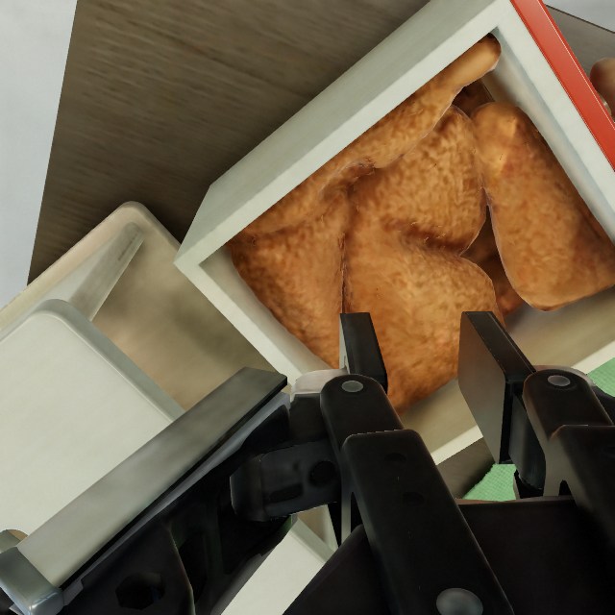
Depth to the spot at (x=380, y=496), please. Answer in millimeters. Approximately 87 millimeters.
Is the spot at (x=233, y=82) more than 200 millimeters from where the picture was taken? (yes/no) yes
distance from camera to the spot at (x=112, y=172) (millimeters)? 273 millimeters, roughly.
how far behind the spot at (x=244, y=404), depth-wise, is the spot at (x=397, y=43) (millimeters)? 110 millimeters behind.
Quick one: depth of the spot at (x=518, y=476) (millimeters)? About 133 millimeters from the camera.
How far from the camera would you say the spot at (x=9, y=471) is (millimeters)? Estimated at 201 millimeters.
